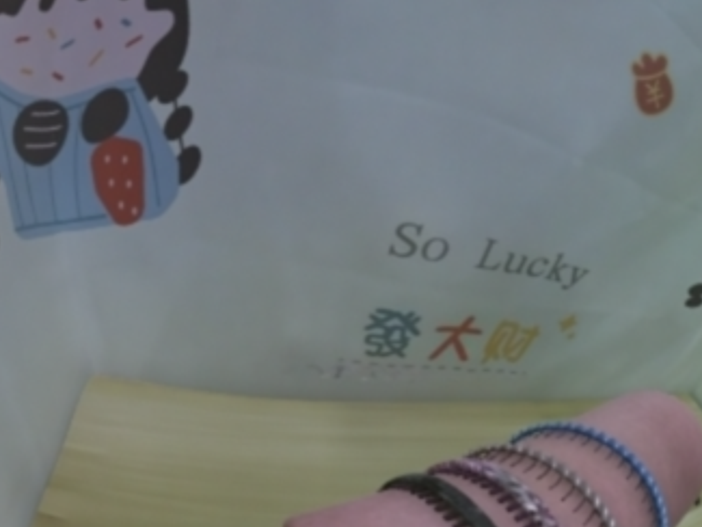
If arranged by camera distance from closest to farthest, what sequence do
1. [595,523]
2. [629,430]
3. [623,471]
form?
[595,523]
[623,471]
[629,430]

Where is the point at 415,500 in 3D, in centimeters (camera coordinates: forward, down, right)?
(13.5, 9.4, 2.3)

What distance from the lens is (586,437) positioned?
169 millimetres

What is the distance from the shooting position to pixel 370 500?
0.469ft

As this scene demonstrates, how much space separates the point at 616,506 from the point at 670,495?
0.06 meters

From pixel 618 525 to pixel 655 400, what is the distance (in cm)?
12.8

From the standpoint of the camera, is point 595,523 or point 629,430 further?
point 629,430

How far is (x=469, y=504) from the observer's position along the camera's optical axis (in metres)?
0.12

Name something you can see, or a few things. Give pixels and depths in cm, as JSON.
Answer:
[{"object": "silver comb headband", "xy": [586, 491], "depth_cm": 12.5}, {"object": "black toothed headband", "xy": [469, 510], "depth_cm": 11.8}]

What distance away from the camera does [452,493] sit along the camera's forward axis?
0.422 feet

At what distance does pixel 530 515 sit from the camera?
4.61 inches

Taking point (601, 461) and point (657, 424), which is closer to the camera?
point (601, 461)

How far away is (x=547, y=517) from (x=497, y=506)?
0.02 metres

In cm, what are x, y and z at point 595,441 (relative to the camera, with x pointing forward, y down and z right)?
(16.3, 9.3, 12.7)

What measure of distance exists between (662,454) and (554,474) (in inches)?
3.37

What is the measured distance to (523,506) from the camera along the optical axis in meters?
0.12

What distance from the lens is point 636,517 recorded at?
122 millimetres

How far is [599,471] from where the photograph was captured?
0.14 m
